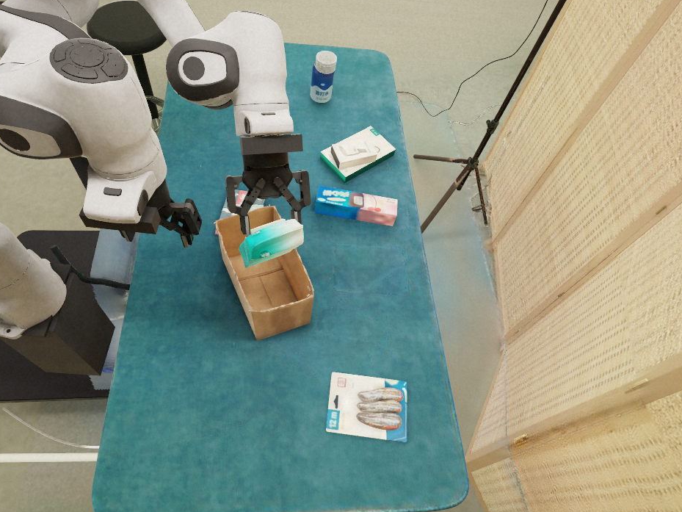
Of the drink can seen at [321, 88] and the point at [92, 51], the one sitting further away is the drink can seen at [321, 88].
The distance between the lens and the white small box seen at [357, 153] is 1.25 metres.
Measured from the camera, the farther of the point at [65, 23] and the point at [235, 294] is the point at [235, 294].
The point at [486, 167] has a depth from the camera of 2.34 metres.
